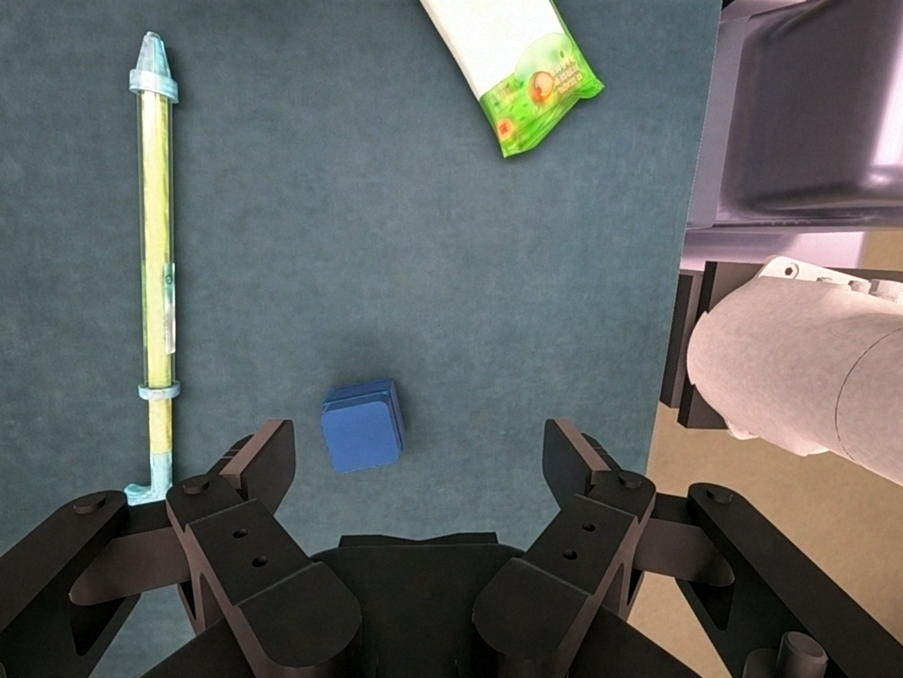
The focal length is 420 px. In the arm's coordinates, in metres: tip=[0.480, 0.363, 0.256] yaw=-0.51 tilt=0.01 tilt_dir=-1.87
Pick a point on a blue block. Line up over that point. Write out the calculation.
Blue block: pixel (374, 409)
Going straight down, the gripper lands at: (422, 316)
Error right in the image ≈ -0.041 m
Error up in the image ≈ -0.074 m
Image right, in the arm's axes = (cos(yaw), sin(yaw)) = (cos(-0.51), sin(-0.51)) = (0.873, -0.488)
Image up, in the arm's axes = (-sin(yaw), cos(yaw)) = (0.488, 0.873)
Move = error right · image right + error up · image up = -0.041 · (0.873, -0.488) + (-0.074) · (0.488, 0.873) = (-0.072, -0.045) m
New position = tip + move = (0.480, 0.363) + (-0.072, -0.045) = (0.408, 0.318) m
Distance to move = √((-0.072)² + (-0.045)²) = 0.085 m
Already lined up (within 0.02 m)? 0.085 ≥ 0.02, so no
